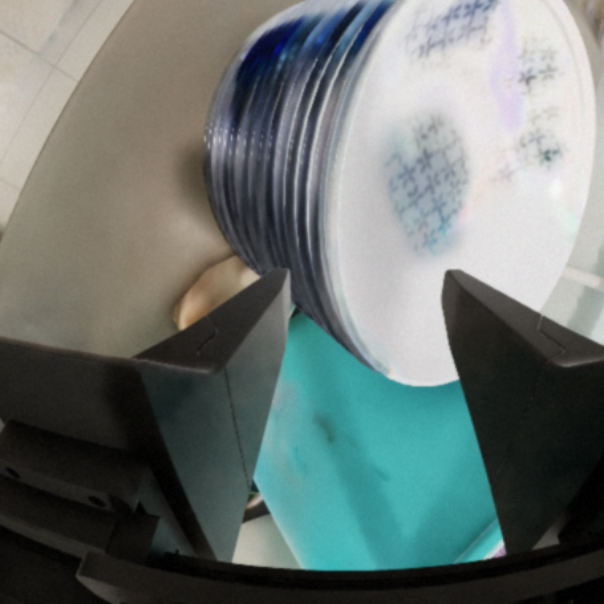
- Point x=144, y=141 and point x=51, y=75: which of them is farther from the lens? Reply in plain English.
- Point x=51, y=75 is further.
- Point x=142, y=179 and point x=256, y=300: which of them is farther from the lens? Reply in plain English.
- Point x=142, y=179 is further.
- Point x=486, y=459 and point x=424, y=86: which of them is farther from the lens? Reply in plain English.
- Point x=424, y=86 is further.
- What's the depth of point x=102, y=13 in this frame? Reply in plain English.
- Its depth is about 0.750 meters.
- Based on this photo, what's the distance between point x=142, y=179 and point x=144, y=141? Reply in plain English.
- 0.030 meters or so.
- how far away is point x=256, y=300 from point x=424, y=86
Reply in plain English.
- They're about 0.186 meters apart.
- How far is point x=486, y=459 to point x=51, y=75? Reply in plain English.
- About 1.083 meters apart.
